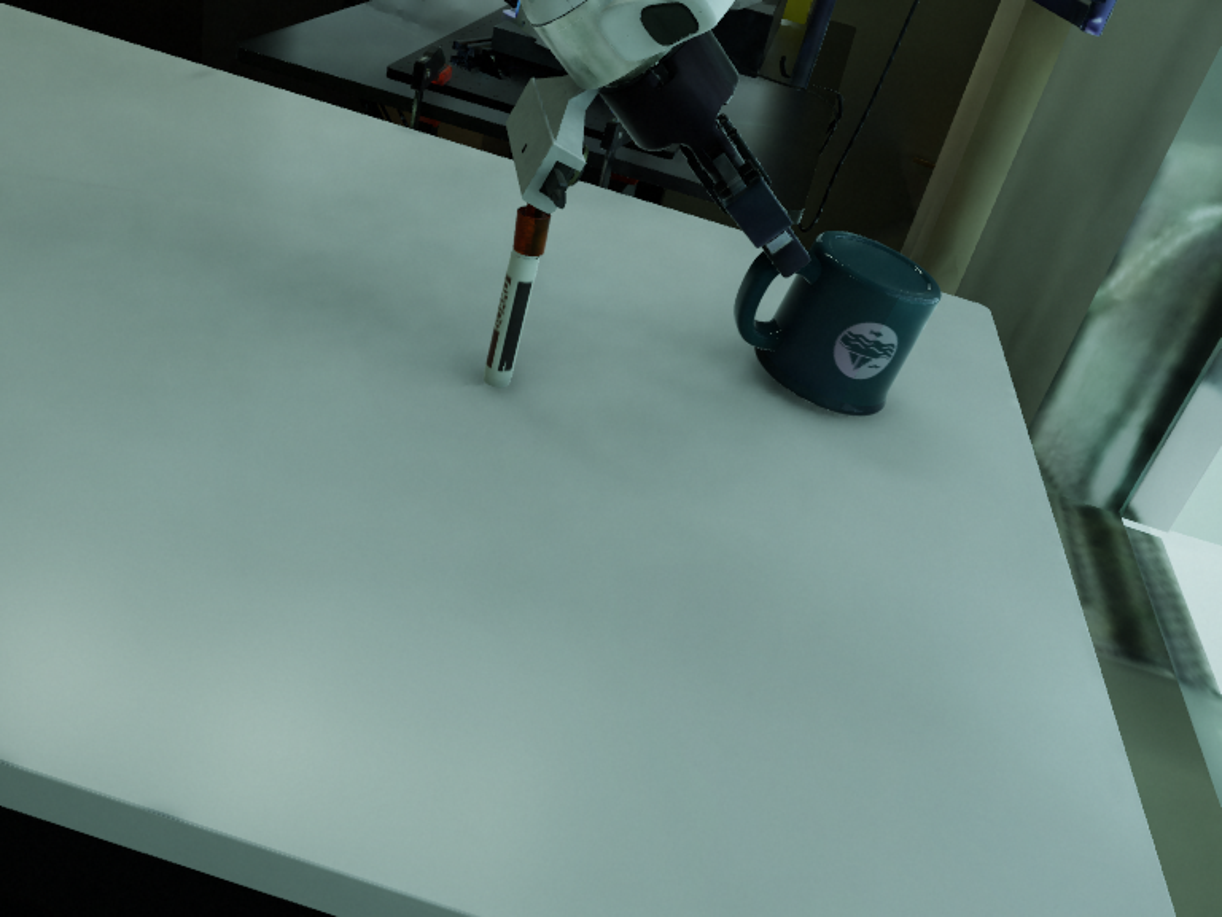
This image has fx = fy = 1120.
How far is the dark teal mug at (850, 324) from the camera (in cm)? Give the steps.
Real span: about 12.5 cm
Opposite edges: (746, 270), (908, 355)
Apparent span = sqrt((908 - 746)^2 + (355 - 270)^2) = 183 px
Depth = focal length * real span / apparent span = 1120 * 12.5 / 183 = 76.5 cm
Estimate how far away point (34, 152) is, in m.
0.84
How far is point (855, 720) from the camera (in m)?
0.53
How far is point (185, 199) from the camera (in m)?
0.83
